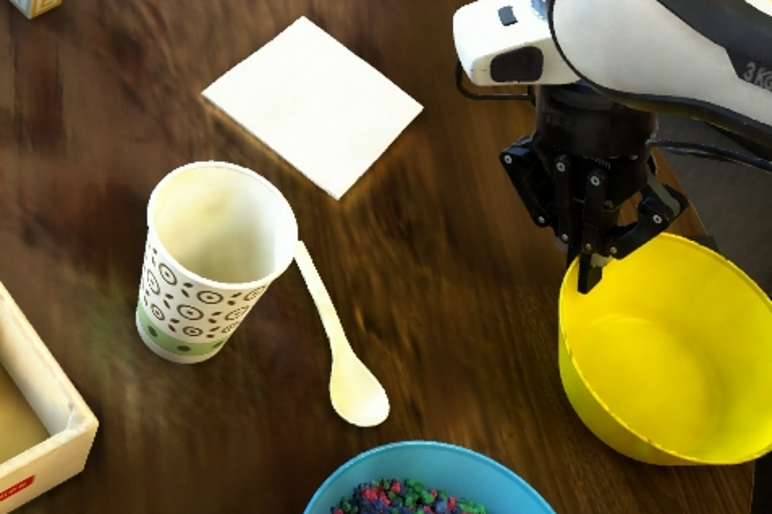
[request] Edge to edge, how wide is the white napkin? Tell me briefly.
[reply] Measured across, the white napkin comes to 12.3 cm.
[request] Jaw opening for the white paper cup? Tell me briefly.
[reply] A grasp on the white paper cup requires a jaw opening of about 8.1 cm.
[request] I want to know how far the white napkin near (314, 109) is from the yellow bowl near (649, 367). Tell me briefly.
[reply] The white napkin near (314, 109) and the yellow bowl near (649, 367) are 30.2 cm apart.
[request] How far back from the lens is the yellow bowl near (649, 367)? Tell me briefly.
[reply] The range from the camera to the yellow bowl near (649, 367) is 94.2 cm.
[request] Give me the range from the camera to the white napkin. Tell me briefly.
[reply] In this image, the depth of the white napkin is roughly 98.8 cm.
